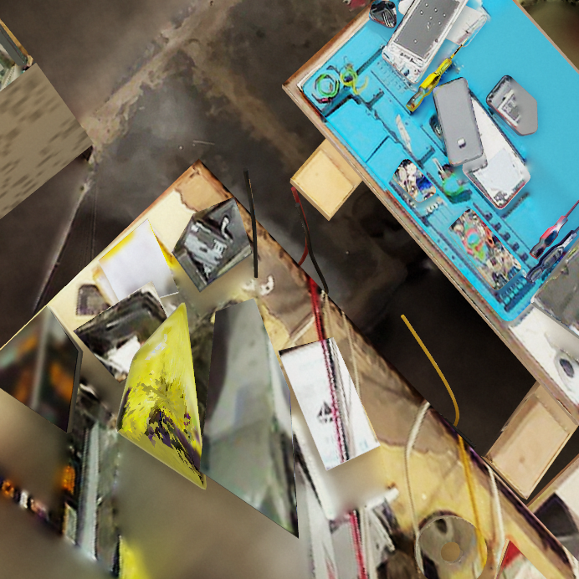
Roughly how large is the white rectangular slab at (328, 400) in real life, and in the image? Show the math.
Real size ≈ 16.1 cm
Endpoints: (304, 343), (353, 458)
Apparent size = sqrt((353 - 304)^2 + (458 - 343)^2) = 125 px
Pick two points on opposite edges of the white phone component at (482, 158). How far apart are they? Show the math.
Real size ≈ 7.3 cm
Endpoints: (463, 172), (506, 141)
Apparent size = sqrt((506 - 463)^2 + (172 - 141)^2) = 53 px
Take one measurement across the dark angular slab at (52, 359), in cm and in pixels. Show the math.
Real size ≈ 11.1 cm
Endpoints: (23, 404), (71, 333)
Apparent size = sqrt((71 - 23)^2 + (404 - 333)^2) = 86 px
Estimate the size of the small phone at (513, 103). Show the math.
Real size ≈ 8.2 cm
Endpoints: (495, 85), (537, 128)
Apparent size = sqrt((537 - 495)^2 + (128 - 85)^2) = 60 px
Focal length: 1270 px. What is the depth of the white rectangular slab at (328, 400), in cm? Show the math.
Depth = focal length * real size / apparent size = 1270 * 16.1 / 125 = 163.6 cm
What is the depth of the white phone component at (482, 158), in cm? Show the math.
Depth = focal length * real size / apparent size = 1270 * 7.3 / 53 = 174.9 cm
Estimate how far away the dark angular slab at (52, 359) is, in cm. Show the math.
Depth = focal length * real size / apparent size = 1270 * 11.1 / 86 = 163.9 cm
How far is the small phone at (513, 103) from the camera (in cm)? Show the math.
Depth = focal length * real size / apparent size = 1270 * 8.2 / 60 = 173.6 cm
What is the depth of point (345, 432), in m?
1.654
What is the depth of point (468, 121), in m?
1.739
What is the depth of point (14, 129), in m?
2.000
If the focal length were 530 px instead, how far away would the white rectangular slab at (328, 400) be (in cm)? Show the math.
Depth = focal length * real size / apparent size = 530 * 16.1 / 125 = 68.3 cm
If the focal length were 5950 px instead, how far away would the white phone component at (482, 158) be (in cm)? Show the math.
Depth = focal length * real size / apparent size = 5950 * 7.3 / 53 = 819.5 cm
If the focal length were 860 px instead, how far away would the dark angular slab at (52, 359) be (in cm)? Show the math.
Depth = focal length * real size / apparent size = 860 * 11.1 / 86 = 111.0 cm
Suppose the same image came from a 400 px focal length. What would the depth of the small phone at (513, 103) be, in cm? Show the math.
Depth = focal length * real size / apparent size = 400 * 8.2 / 60 = 54.7 cm
